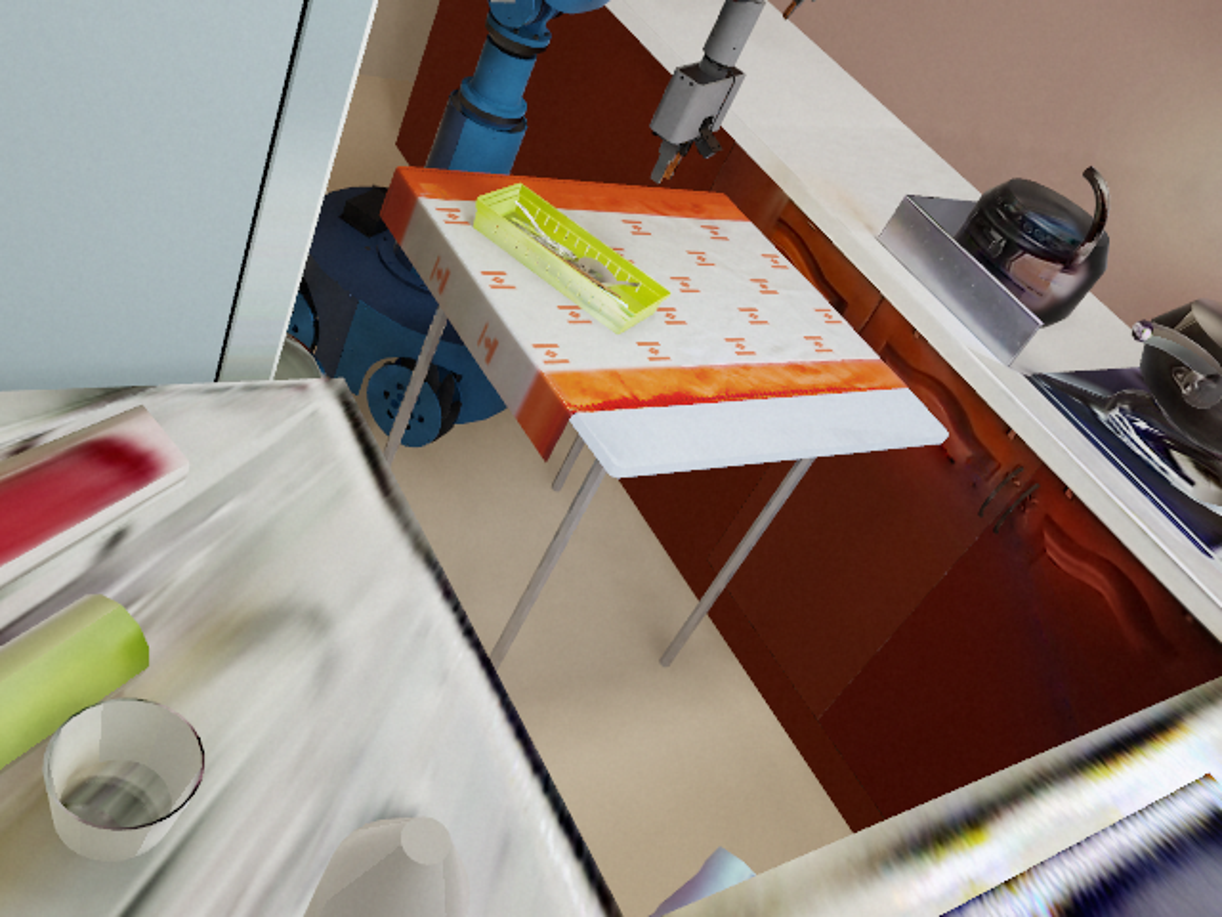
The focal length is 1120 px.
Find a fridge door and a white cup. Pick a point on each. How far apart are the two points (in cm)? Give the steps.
Fridge door: pixel (247, 350), depth ≈ 116.1 cm
White cup: pixel (94, 789), depth ≈ 75.3 cm
Difference across the image ≈ 33.5 cm
Depth difference = 116.1 - 75.3 = 40.8 cm
Distance = sqrt(difference across the image^2 + depth difference^2) = sqrt(33.5^2 + 40.8^2) = 52.8 cm
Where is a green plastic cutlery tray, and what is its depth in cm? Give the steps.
Location: (497, 207)
Edges: (481, 195), (649, 316)
Apparent size = sqrt((649 - 481)^2 + (316 - 195)^2) = 207 px
Real size ≈ 31.0 cm
Depth = focal length * real size / apparent size = 1120 * 31.0 / 207 = 167.7 cm
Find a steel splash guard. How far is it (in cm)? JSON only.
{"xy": [927, 256], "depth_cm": 192.2}
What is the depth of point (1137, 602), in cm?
163.2
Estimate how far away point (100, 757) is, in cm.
76.6
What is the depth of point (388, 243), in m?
2.404
